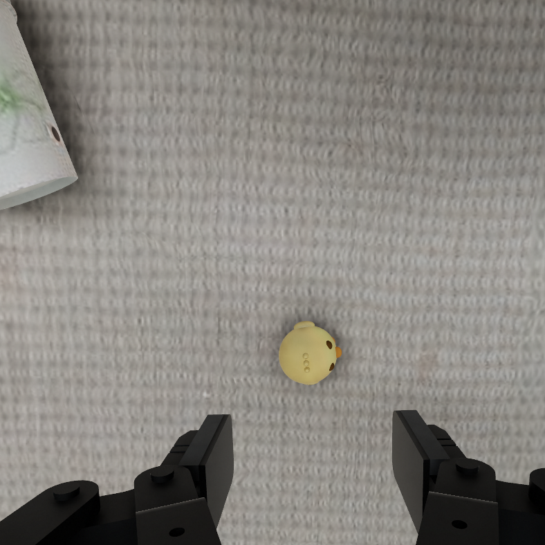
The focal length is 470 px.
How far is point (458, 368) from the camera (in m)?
0.30
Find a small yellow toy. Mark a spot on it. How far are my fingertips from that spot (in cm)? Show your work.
Where the fingertips would meet: at (313, 445), depth ≈ 14.8 cm
Small yellow toy: at (309, 346), depth ≈ 25.8 cm
Ahead = object depth − fingertip depth = 25.8 − 14.8 = 11.0 cm
Right of the fingertips ≈ -0.2 cm
Down from the fingertips ≈ -2.4 cm
Straight-line distance = √(ahead² + right² + down²) = √(11.0² + (-0.2)² + (-2.4)²) = 11.3 cm
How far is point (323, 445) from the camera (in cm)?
30.3
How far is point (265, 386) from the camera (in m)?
0.29
